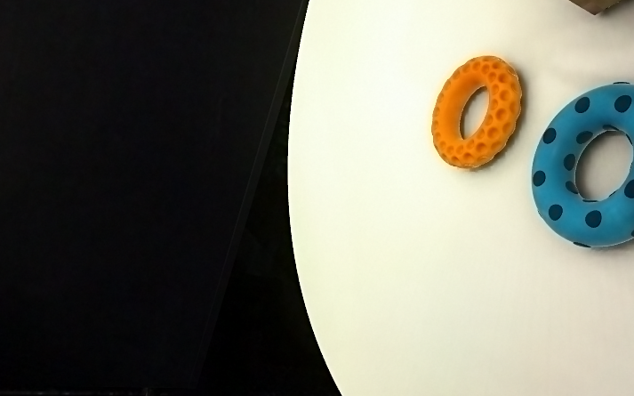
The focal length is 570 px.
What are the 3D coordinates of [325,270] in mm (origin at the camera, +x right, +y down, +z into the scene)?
(10, 81, 625)

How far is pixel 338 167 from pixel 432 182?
6.97 inches

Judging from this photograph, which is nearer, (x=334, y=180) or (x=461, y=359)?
(x=461, y=359)

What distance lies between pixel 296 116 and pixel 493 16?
36.4 centimetres

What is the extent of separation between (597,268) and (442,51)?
10.34 inches

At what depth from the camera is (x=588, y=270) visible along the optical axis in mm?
332

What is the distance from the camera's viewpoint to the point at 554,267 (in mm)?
355

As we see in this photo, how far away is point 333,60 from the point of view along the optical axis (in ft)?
2.336

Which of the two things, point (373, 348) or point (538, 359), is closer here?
point (538, 359)

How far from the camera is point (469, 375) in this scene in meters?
0.400

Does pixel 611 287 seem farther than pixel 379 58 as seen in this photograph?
No

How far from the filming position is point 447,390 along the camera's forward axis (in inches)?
16.43

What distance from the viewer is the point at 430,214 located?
0.480 m

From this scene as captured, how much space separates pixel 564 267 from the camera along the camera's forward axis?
1.141 feet

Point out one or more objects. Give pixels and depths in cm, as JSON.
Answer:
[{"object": "orange ring", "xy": [501, 107], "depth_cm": 39.9}]

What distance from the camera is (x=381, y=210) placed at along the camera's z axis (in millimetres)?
550

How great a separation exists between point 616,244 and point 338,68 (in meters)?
0.454

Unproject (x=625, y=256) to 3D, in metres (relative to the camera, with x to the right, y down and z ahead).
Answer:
(0.179, 0.034, 0.312)
